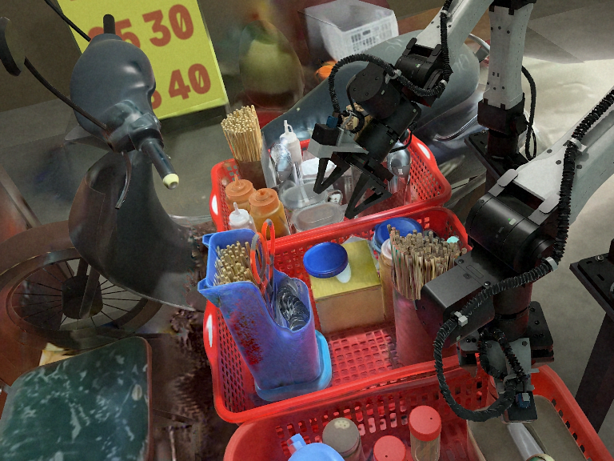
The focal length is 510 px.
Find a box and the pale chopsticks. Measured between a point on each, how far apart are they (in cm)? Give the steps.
Box: at (362, 306), depth ≈ 88.3 cm
Pale chopsticks: at (237, 130), depth ≈ 99.8 cm
Difference across the image ≈ 40.4 cm
Depth difference = 99.8 - 88.3 = 11.5 cm
Distance = √(difference across the image² + depth difference²) = √(40.4² + 11.5²) = 42.0 cm
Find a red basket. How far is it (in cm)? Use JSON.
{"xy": [388, 378], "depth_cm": 70.7}
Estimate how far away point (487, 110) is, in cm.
102.3
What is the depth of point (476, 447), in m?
0.649
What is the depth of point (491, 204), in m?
0.494
